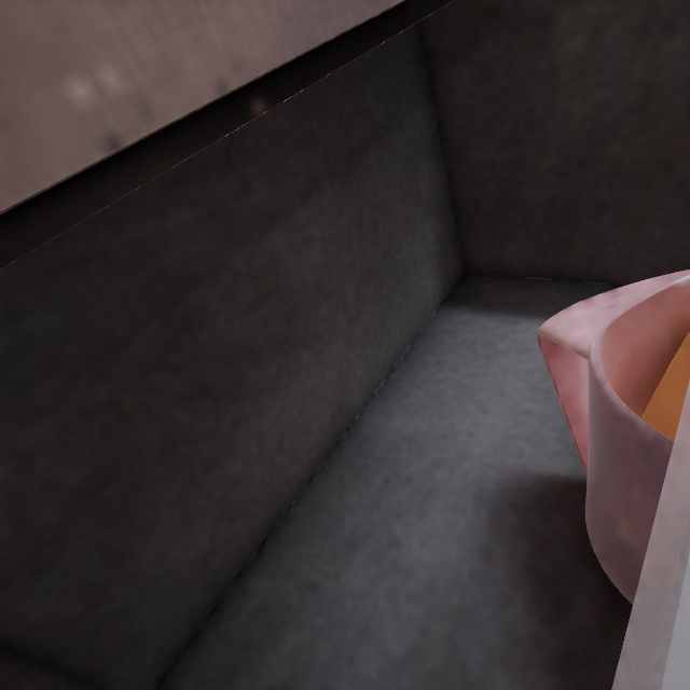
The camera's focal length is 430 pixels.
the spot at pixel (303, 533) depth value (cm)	24.4
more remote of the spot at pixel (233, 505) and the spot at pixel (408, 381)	spot at pixel (408, 381)
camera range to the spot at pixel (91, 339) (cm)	15.8
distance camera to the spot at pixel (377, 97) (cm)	25.2
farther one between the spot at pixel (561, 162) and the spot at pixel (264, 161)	spot at pixel (561, 162)
